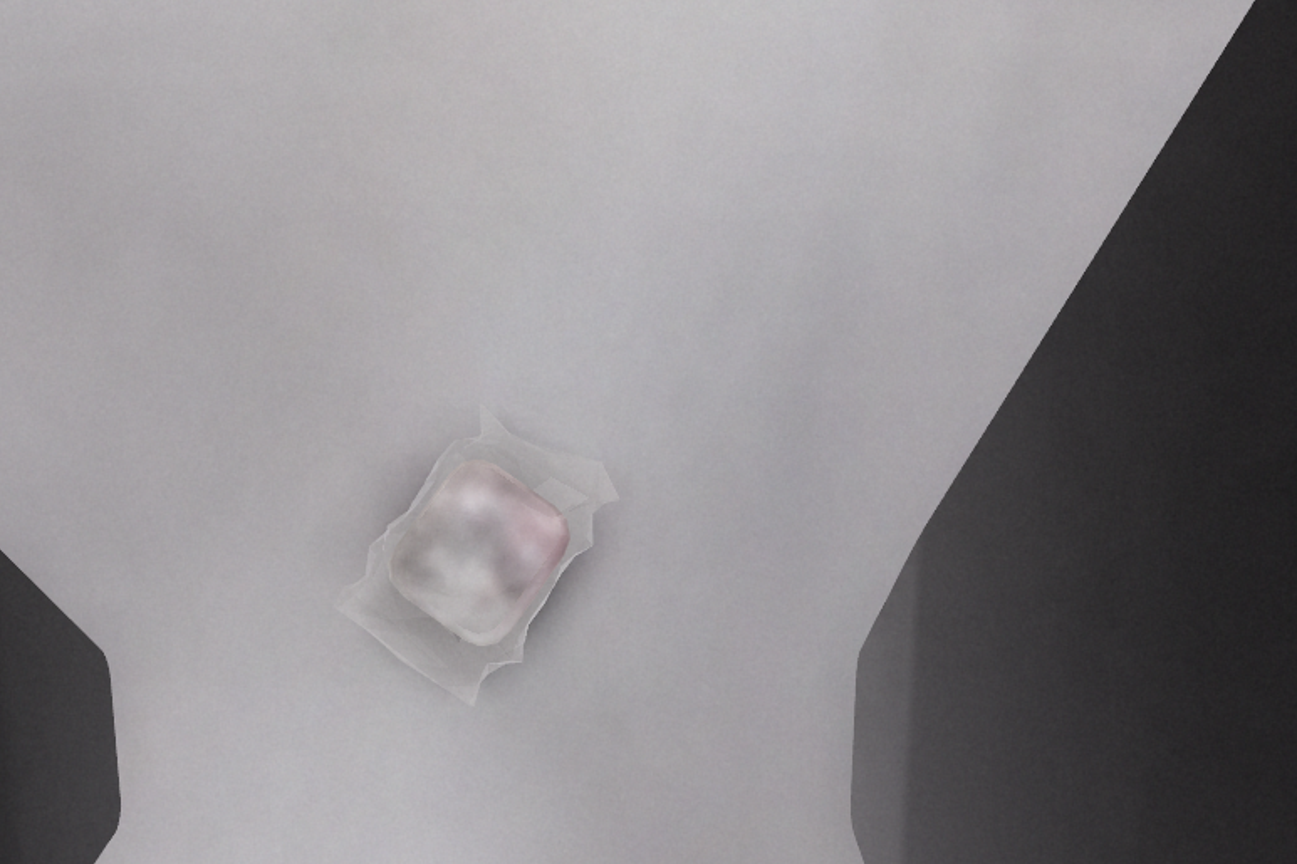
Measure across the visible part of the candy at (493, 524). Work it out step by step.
Real size ≈ 2.5 cm
Edges: (407, 664), (544, 444)
Size in the image = sqrt((544 - 407)^2 + (664 - 444)^2) = 259 px
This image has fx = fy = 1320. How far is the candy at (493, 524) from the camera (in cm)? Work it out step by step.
Distance = focal length * real size / size in the image = 1320 * 2.5 / 259 = 12.7 cm
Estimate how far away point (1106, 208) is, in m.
0.143
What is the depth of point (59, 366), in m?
0.138
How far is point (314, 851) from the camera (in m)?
0.124
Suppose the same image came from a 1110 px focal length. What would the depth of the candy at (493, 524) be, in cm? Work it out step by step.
Distance = focal length * real size / size in the image = 1110 * 2.5 / 259 = 10.7 cm
